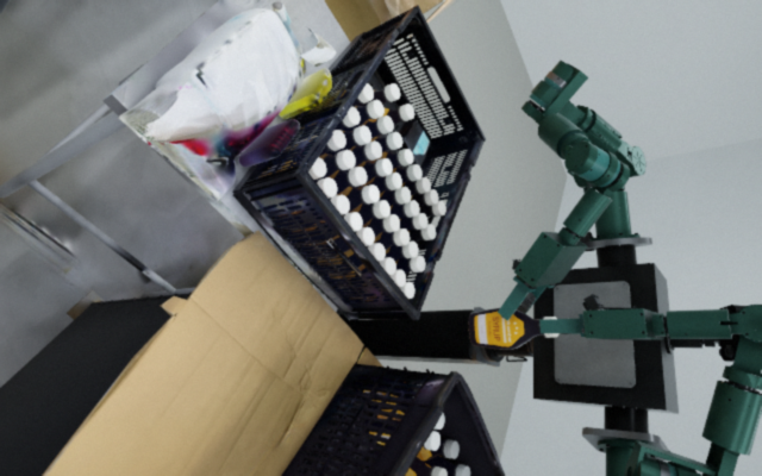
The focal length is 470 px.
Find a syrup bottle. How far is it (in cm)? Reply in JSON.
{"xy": [494, 337], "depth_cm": 90.8}
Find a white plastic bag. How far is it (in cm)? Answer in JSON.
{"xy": [226, 71], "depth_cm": 78.7}
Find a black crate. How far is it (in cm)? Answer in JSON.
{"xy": [255, 188], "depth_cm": 85.4}
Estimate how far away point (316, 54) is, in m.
0.940
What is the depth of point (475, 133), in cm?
134.5
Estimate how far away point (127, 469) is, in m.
0.685
